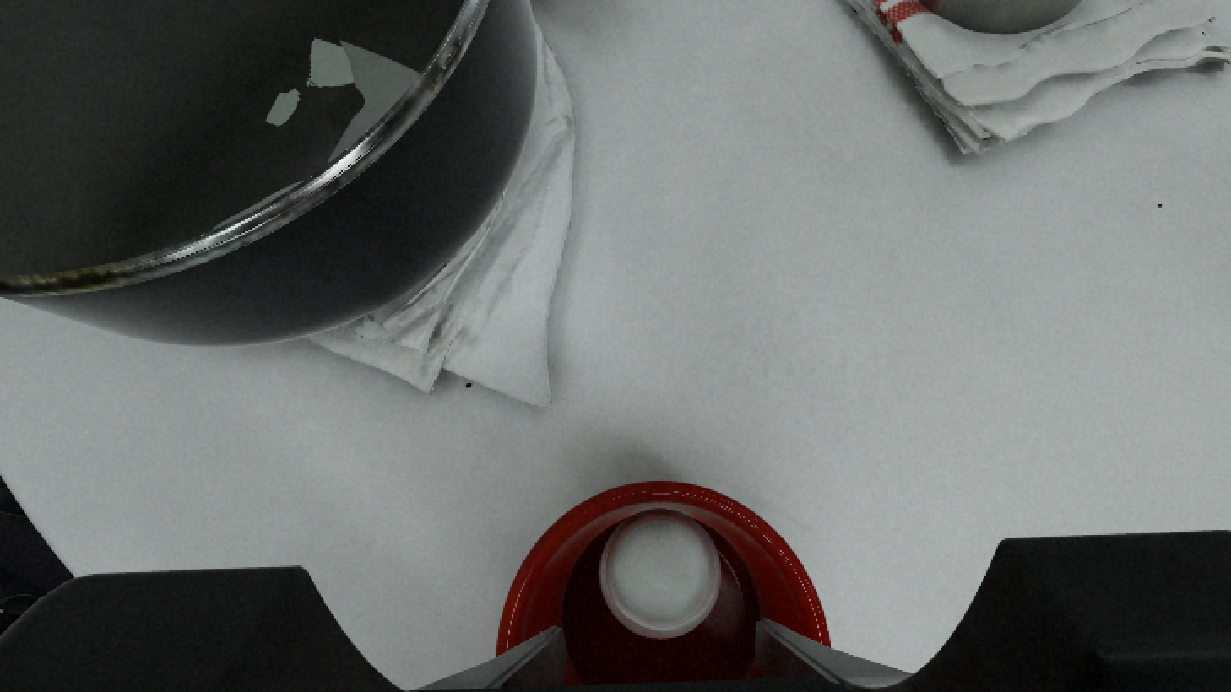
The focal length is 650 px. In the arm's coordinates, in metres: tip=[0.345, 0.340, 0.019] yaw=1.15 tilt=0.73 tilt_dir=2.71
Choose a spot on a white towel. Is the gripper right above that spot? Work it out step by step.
White towel: pixel (1130, 41)
Spot straight below the gripper: (659, 615)
Error right in the picture ≈ 0.224 m
Error up in the picture ≈ 0.223 m
Picture right, in the arm's axes = (cos(yaw), sin(yaw)) = (cos(1.15), sin(1.15)) = (0.408, 0.913)
Picture up, in the arm's axes = (-sin(yaw), cos(yaw)) = (-0.913, 0.408)
Move = error right * picture right + error up * picture up = 0.224 * (0.408, 0.913) + 0.223 * (-0.913, 0.408) = (-0.112, 0.295) m
Goal = tip + move = (0.345, 0.340) + (-0.112, 0.295) = (0.233, 0.635) m
Length of the move = sqrt((-0.112)^2 + 0.295^2) = 0.316 m
Lined up (within 0.02 m)? 0.316 >= 0.02, so no
